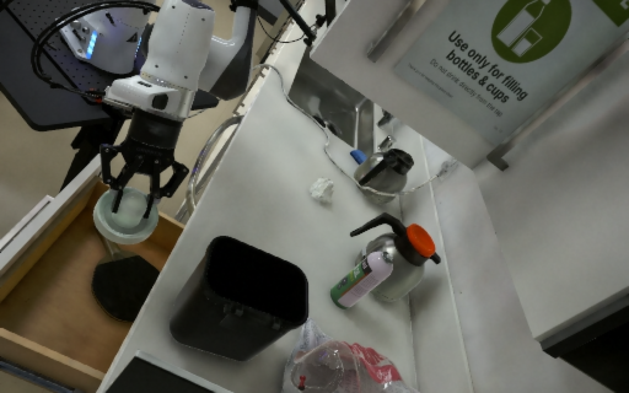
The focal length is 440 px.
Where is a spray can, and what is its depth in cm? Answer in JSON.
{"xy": [361, 280], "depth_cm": 97.7}
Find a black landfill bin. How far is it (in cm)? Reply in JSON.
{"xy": [251, 283], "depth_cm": 80.4}
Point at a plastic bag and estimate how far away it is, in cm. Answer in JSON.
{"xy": [322, 361], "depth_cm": 72.8}
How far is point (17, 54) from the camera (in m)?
1.049
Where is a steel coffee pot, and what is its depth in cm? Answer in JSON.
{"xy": [397, 289], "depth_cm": 110.9}
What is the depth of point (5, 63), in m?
1.009
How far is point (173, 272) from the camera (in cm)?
82.4
